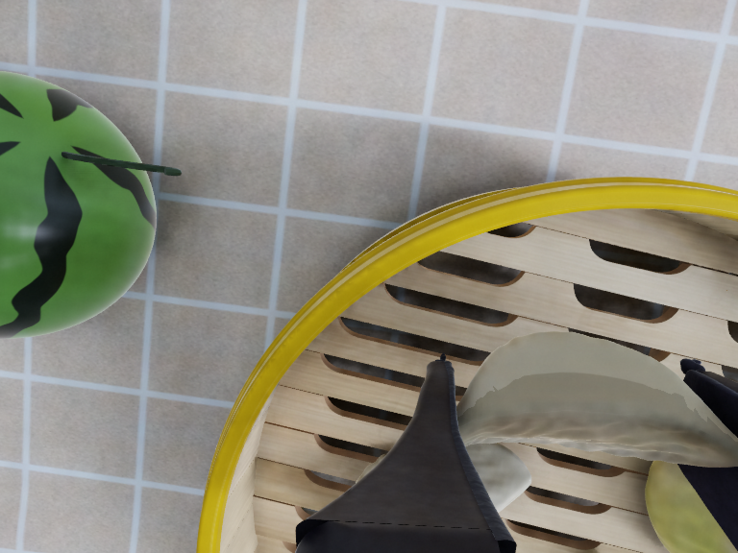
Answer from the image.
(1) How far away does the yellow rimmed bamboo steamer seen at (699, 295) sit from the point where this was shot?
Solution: approximately 14.7 cm
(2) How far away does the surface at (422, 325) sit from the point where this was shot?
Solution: approximately 15.2 cm
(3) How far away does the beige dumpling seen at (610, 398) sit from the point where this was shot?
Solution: approximately 10.1 cm
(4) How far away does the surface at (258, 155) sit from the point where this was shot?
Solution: approximately 17.3 cm
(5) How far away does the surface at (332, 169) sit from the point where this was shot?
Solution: approximately 17.3 cm
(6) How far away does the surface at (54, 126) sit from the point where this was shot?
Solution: approximately 12.0 cm
